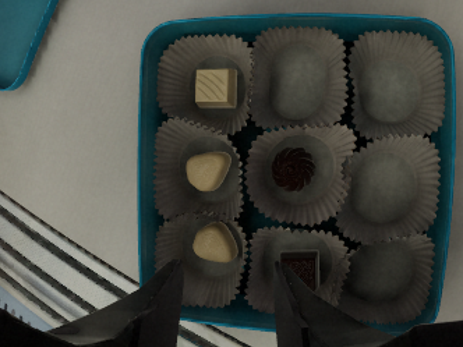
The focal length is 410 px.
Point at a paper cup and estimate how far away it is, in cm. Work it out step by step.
Position in the image: (388, 197)
Edge pixels: (387, 136), (387, 241)
Apparent size = 241 − 136 = 105 px
Real size ≈ 6.4 cm
Distance from the camera = focal length × real size / apparent size = 410 × 6.4 / 105 = 25.0 cm
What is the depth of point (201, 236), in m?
0.271
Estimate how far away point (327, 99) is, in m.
0.255
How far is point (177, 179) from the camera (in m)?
0.287
